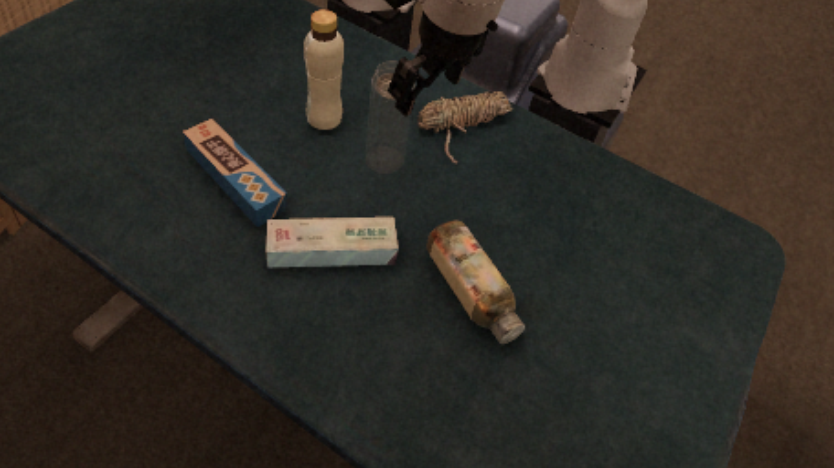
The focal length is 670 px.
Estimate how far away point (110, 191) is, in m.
1.042
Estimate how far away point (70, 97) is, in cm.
117.8
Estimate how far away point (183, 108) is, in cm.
118.4
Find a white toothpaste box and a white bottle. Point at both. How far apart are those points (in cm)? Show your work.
White toothpaste box: pixel (353, 238), depth ≈ 97.0 cm
White bottle: pixel (326, 46), depth ≈ 104.9 cm
Gap in the image plane ≈ 29.4 cm
Depth gap = 104.9 − 97.0 = 7.9 cm
Total distance = √(gap in the image plane² + depth gap²) = √(29.4² + 7.9²) = 30.4 cm
